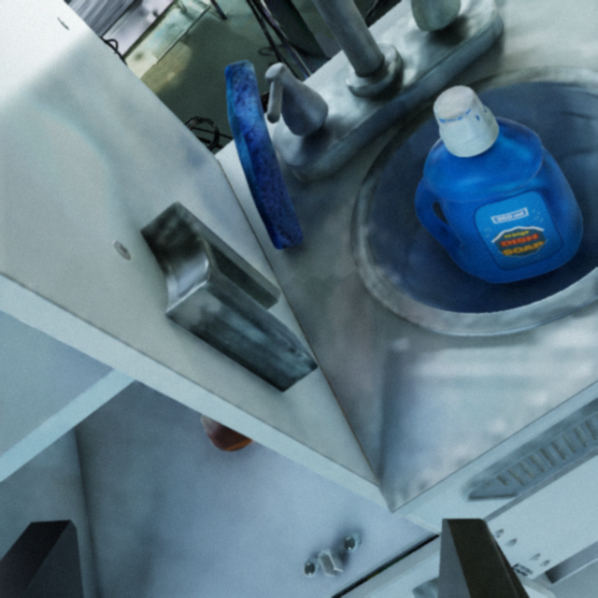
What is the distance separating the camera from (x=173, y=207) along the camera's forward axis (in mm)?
222

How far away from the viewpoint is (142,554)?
0.45 m

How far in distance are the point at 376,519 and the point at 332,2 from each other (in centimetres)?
29.5

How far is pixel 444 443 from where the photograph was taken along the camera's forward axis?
27.7 cm

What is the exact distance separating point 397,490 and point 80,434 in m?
0.35

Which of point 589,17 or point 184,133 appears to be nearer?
point 589,17

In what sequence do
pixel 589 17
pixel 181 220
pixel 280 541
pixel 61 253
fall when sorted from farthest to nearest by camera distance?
pixel 280 541 → pixel 589 17 → pixel 181 220 → pixel 61 253

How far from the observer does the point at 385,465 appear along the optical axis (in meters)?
0.29

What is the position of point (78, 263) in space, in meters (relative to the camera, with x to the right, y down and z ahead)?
(-0.060, -0.010, 0.170)

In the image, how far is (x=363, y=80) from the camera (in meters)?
0.38

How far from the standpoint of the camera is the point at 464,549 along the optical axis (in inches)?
3.20

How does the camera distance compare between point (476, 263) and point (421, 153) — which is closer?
point (476, 263)

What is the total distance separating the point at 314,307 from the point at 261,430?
144 mm

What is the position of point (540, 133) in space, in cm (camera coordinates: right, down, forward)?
(14.1, -9.7, 36.6)

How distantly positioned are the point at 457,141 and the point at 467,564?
0.24 metres

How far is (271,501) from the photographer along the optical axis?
0.41 m

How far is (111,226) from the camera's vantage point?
20.7 centimetres
